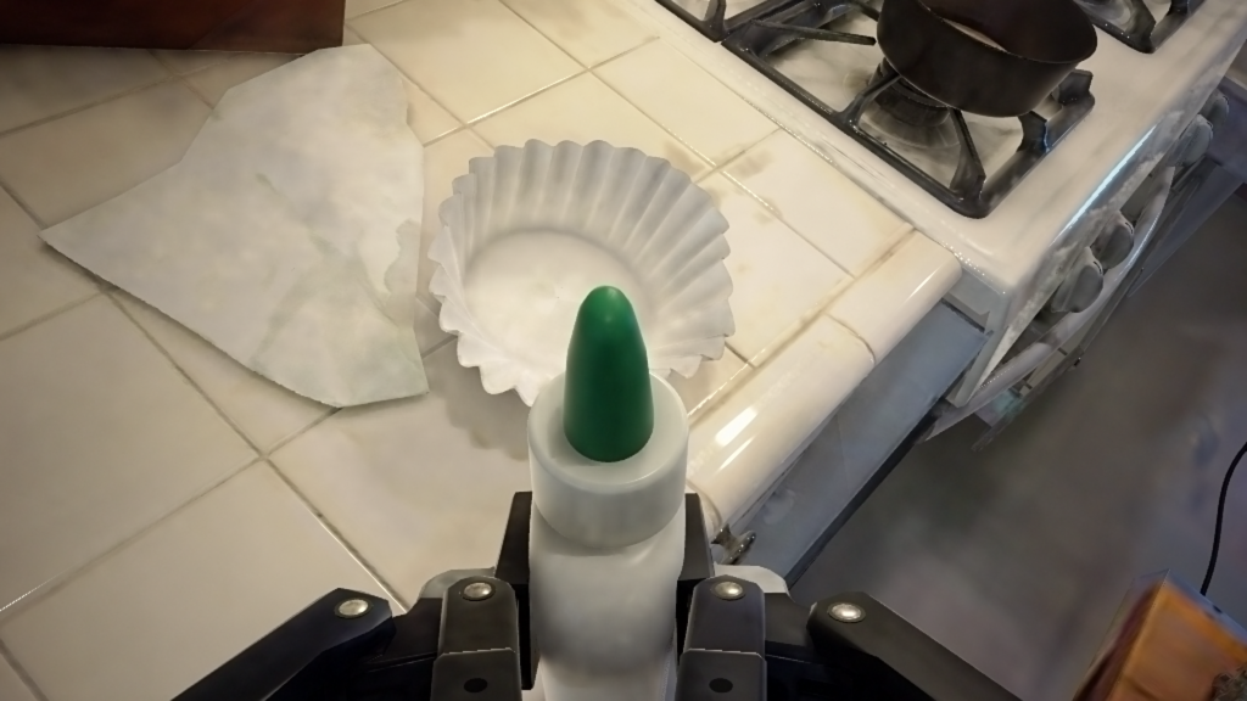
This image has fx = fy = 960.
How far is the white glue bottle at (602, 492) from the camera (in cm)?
15.8
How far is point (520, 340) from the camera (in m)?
0.475
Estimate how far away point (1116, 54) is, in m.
0.888
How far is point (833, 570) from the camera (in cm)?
155.5
